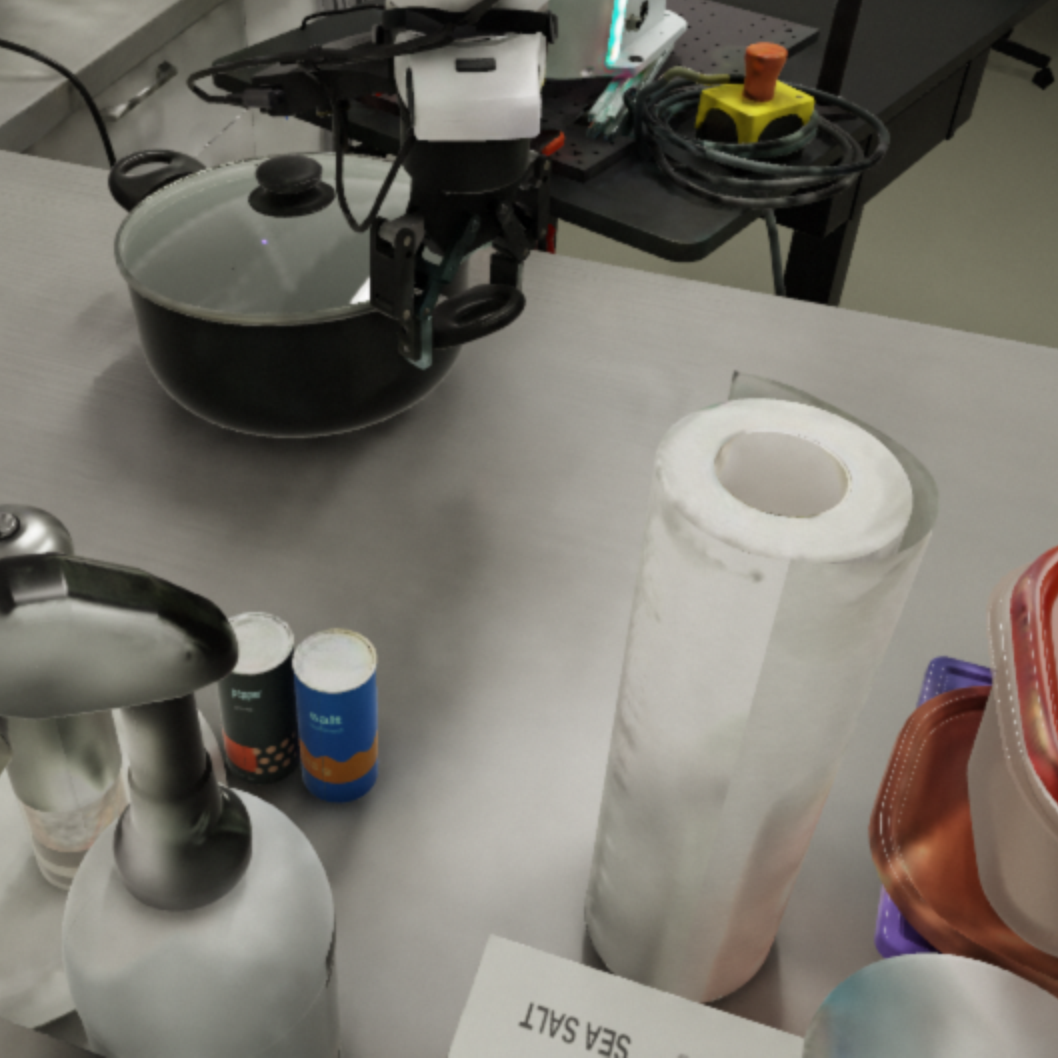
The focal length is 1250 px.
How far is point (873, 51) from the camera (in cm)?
136.8
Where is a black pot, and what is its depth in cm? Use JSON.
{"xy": [199, 371], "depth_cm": 81.7}
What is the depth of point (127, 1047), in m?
0.433
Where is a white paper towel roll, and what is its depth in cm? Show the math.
Location: (719, 677)
Opposite edges: (624, 649), (850, 737)
Span in pixels = sqrt((850 - 624)^2 + (737 - 649)^2) = 243 px
Real span: about 8.8 cm
Depth = focal length * real span / span in pixels = 1250 * 8.8 / 243 = 45.3 cm
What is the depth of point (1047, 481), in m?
0.853
